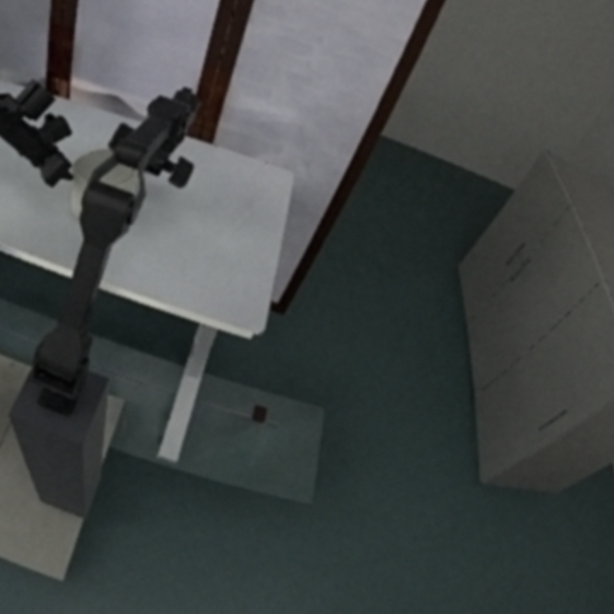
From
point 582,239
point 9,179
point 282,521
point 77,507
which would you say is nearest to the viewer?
point 9,179

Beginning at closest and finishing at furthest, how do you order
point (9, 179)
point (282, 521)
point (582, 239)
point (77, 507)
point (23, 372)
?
point (9, 179) → point (77, 507) → point (23, 372) → point (282, 521) → point (582, 239)

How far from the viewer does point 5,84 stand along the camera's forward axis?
1.222m

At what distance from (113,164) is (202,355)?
99.5cm

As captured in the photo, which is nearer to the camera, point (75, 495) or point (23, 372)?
point (75, 495)

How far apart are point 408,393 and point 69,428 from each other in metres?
1.542

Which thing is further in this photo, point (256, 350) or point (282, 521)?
point (256, 350)

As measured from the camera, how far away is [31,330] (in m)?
1.619

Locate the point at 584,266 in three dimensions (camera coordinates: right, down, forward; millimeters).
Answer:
(1007, -106, 1650)

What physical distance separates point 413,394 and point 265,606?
104.6 cm

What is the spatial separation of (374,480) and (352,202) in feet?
5.006

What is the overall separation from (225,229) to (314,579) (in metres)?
1.143

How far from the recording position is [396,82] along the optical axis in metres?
1.255

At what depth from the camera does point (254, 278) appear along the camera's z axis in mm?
1134

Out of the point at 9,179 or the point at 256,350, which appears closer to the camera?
the point at 9,179

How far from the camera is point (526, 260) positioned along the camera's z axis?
203.2 centimetres

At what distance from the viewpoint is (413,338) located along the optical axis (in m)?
2.275

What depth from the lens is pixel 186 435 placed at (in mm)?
1635

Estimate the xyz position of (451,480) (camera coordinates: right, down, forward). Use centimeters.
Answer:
(58.0, 69.5, 189.6)

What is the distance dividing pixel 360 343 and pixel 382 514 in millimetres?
732

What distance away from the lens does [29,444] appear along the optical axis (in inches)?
33.34

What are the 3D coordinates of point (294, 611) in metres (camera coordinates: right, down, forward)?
(-0.006, 0.964, 1.410)

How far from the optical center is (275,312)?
2083mm
